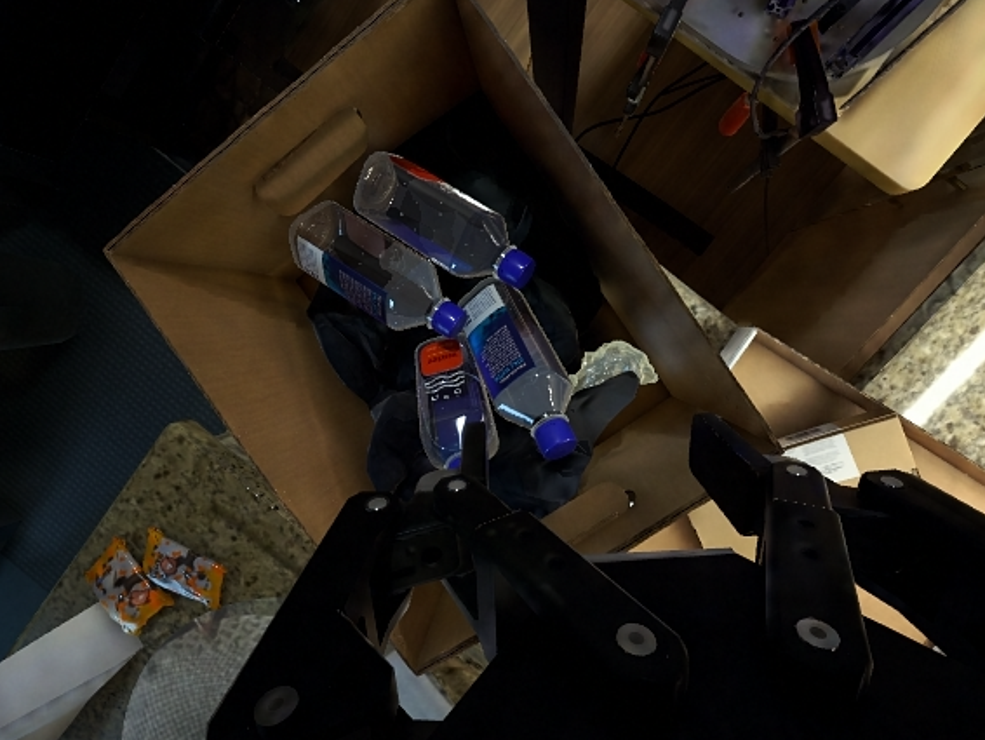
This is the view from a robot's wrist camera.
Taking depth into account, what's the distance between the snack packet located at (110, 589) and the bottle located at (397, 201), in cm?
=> around 51.9 centimetres
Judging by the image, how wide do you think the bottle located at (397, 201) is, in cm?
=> around 6.5 centimetres
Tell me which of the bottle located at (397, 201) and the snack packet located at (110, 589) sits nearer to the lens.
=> the bottle
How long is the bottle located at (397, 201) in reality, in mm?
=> around 152 millimetres
